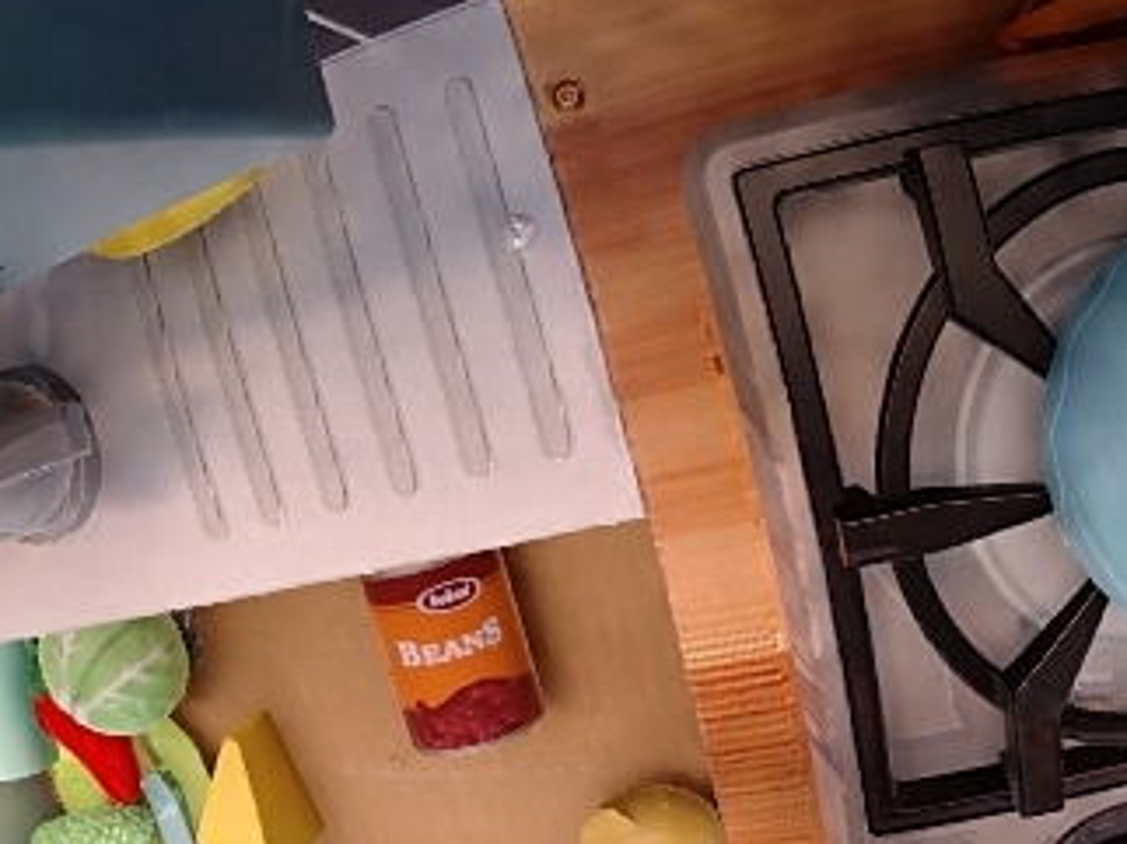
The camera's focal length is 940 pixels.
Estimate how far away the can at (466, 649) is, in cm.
28.5
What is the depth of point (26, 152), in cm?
7.4
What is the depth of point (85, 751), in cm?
34.4
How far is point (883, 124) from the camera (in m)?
0.151
